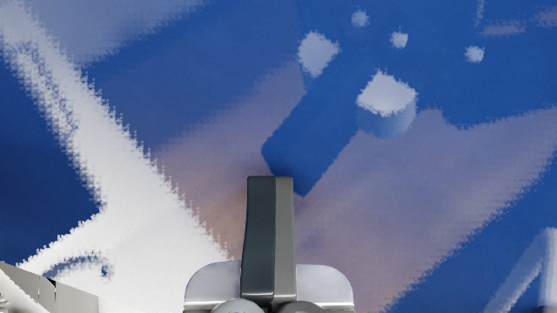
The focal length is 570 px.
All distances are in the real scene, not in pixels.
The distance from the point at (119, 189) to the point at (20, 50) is 6.2 cm.
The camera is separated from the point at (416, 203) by 13.3 cm.
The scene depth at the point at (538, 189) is 11.4 cm.
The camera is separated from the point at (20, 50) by 14.0 cm.
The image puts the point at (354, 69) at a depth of 10.5 cm.
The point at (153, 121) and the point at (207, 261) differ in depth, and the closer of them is the point at (153, 121).
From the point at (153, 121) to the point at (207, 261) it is 8.4 cm.
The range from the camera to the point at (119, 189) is 18.8 cm.
